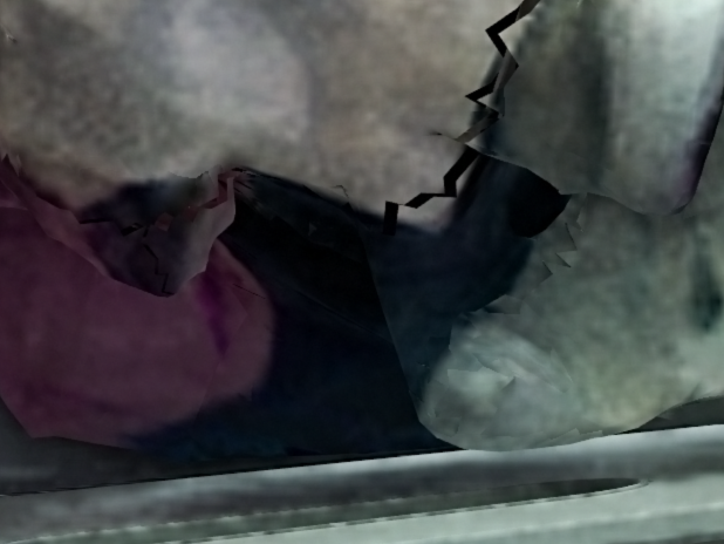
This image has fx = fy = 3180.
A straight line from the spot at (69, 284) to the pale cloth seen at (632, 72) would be 12.1 cm long.
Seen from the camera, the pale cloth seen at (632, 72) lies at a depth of 46.3 cm.
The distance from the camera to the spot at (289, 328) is 53.4 cm.
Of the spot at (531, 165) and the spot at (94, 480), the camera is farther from the spot at (94, 480).
